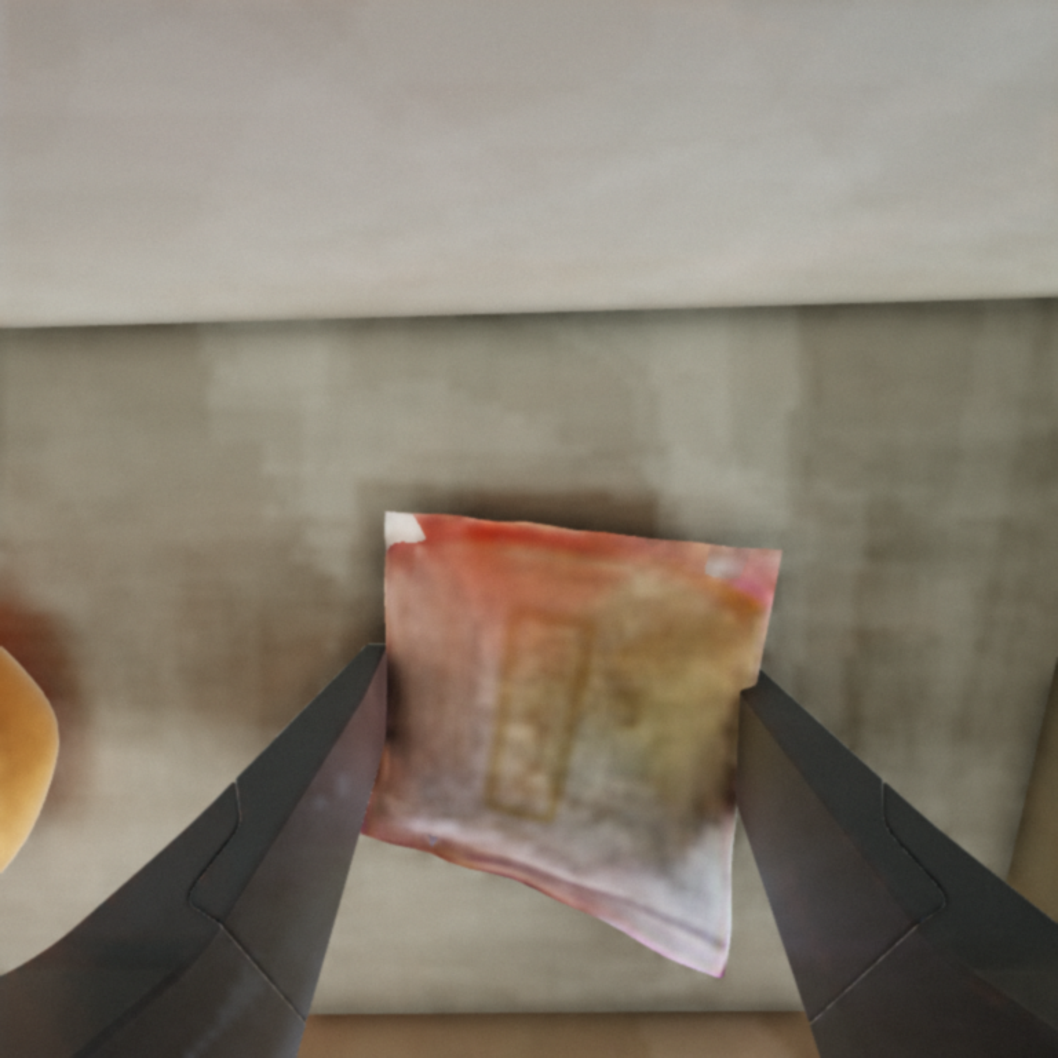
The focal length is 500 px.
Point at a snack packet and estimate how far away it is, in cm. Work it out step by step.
Position in the image: (492, 634)
Opposite edges: (385, 715), (736, 762)
Apparent size = √((736 - 385)² + (762 - 715)²) = 354 px
Physical size ≈ 6.5 cm
Distance from the camera = focal length · physical size / apparent size = 500 · 6.5 / 354 = 9.2 cm
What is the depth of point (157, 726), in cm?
11.9
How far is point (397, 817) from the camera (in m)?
0.100
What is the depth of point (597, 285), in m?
0.079
